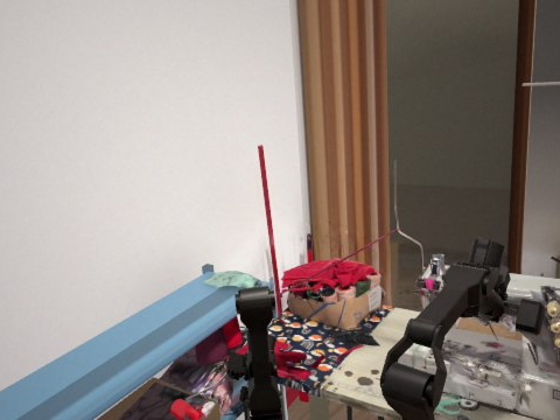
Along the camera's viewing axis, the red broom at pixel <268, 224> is 2.15 meters out.
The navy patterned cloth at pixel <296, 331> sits 1.68 meters from the camera.
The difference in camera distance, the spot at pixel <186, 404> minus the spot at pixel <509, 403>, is 0.28 meters.
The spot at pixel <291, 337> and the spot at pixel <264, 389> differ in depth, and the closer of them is the spot at pixel <264, 389>.
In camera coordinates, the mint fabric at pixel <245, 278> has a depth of 1.74 meters.
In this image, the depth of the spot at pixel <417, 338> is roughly 0.79 meters.
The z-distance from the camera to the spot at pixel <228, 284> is 1.73 meters.
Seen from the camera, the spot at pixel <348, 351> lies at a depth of 1.54 meters.
